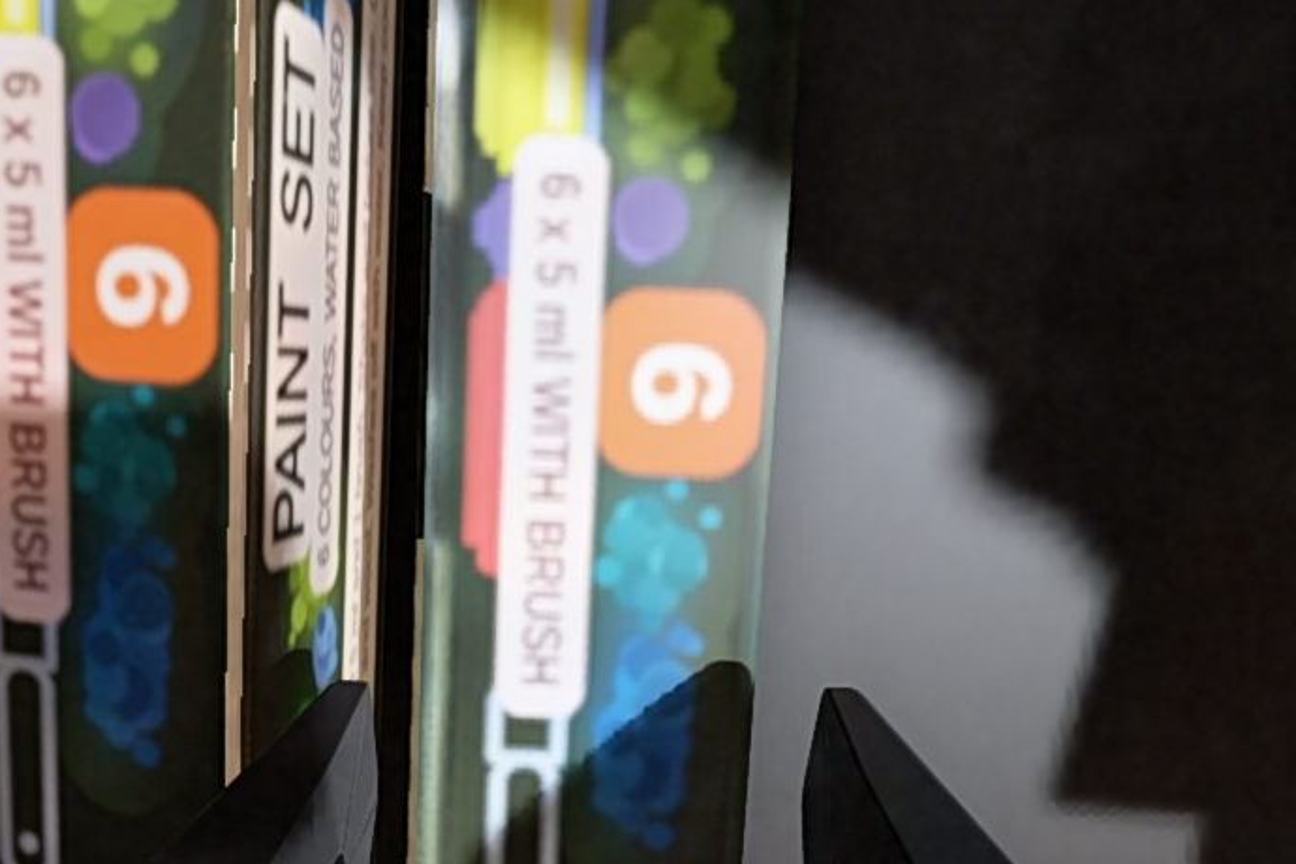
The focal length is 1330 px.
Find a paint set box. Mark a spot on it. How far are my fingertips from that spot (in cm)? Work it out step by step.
Where the fingertips would meet: at (589, 737), depth: about 11.7 cm
Paint set box: at (660, 166), depth: about 12.3 cm
Ahead = object depth - fingertip depth = 12.3 - 11.7 = 0.6 cm
Right of the fingertips: about 0.7 cm
Down from the fingertips: about -5.2 cm
Distance = sqrt(ahead^2 + right^2 + down^2) = sqrt(0.6^2 + 0.7^2 + (-5.2)^2) = 5.3 cm
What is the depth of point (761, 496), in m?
0.128
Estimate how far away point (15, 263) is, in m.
0.124
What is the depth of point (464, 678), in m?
0.131
